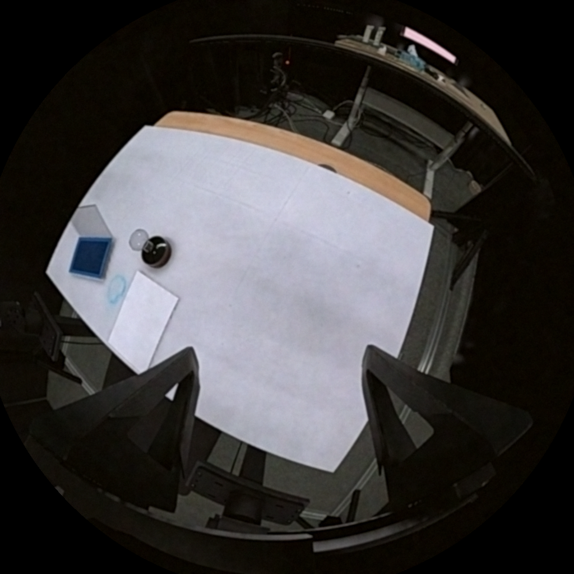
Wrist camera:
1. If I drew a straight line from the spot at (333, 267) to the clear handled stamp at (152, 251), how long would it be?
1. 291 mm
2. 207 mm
1
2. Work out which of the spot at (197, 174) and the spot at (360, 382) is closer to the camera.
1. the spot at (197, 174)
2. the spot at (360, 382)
2
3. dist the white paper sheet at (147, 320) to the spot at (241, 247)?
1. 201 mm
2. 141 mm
1
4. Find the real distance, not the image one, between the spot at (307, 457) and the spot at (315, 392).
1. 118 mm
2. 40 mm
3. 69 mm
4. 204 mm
1
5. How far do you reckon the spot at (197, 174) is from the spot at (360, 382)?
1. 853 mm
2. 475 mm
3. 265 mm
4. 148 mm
2
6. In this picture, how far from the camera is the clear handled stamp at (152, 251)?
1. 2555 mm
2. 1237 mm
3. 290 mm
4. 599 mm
3
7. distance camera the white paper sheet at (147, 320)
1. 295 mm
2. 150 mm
1
